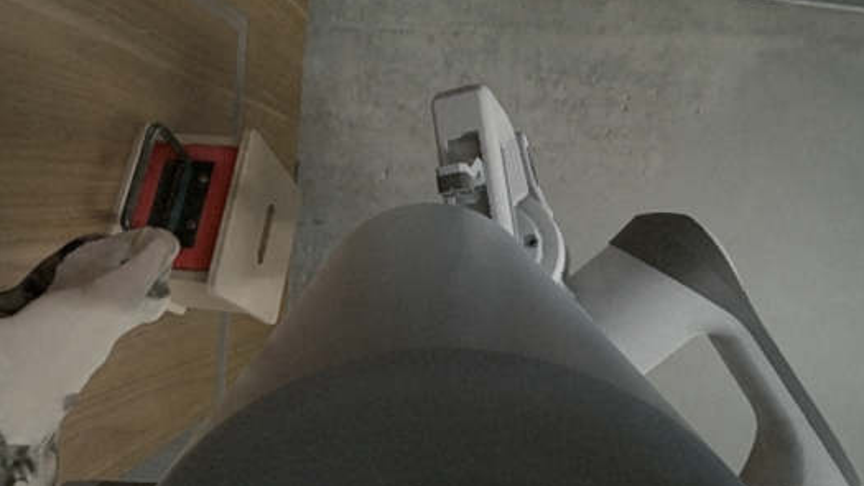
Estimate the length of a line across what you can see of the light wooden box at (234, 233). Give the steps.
True size ≈ 17.0 cm
Edges: (231, 311), (238, 137)
Size in pixels = √((238 - 231)² + (311 - 137)²) = 174 px
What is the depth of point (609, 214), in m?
0.903
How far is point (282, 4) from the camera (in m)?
0.848
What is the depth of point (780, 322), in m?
0.873
